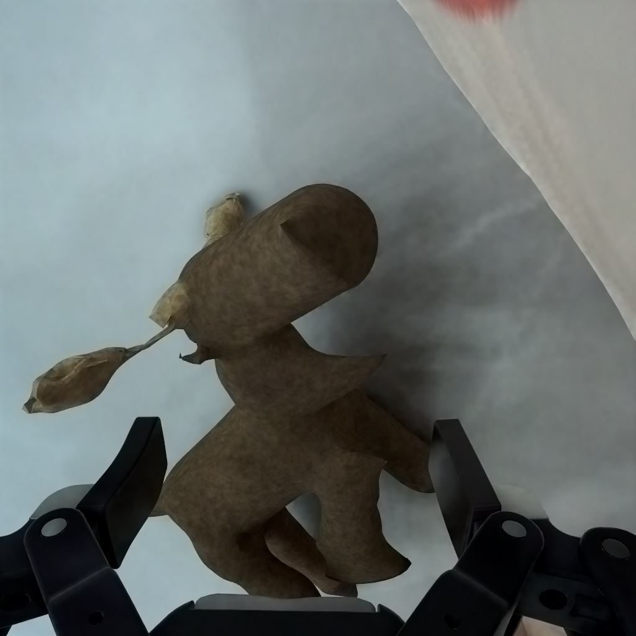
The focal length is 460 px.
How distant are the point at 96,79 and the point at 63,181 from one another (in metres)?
0.044

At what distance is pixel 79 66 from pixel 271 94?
7.2cm

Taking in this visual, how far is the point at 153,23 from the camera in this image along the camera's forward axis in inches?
6.29

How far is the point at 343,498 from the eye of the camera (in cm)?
17.2

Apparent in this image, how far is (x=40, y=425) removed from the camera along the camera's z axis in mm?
261

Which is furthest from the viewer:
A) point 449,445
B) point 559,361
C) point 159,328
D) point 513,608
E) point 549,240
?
point 159,328

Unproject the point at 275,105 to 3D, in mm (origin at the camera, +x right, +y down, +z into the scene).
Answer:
(-15, -76, 167)

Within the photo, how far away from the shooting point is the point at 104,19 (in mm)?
161

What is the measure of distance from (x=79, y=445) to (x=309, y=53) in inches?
9.24

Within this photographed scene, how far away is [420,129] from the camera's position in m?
0.164

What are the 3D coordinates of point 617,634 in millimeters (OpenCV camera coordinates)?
(65, 69, 101)

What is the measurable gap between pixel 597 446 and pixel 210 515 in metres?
0.176

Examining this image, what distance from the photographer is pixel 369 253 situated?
0.120 metres

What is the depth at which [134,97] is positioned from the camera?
0.172 meters

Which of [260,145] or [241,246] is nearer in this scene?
[241,246]

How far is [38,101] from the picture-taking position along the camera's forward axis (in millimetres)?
177

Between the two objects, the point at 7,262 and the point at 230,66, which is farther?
the point at 7,262

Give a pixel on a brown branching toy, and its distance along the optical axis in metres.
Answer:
[253,461], 0.169 metres
